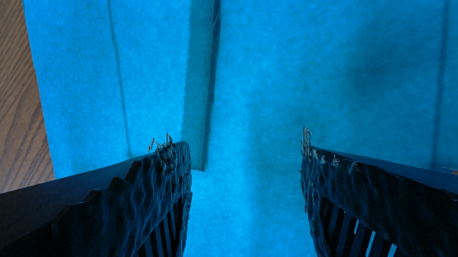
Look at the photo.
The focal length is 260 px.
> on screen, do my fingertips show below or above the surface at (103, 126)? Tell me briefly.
The fingertips appear below the surface at (103, 126) in the photo.
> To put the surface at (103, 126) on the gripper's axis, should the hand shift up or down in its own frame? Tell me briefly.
You'd move down.
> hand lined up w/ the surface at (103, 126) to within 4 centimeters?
No.
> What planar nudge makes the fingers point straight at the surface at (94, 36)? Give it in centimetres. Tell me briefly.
8.7 centimeters left and 3.0 centimeters up in the tool frame.
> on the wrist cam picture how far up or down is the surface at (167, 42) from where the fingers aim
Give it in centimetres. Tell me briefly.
2.9 centimeters up in the wrist view.
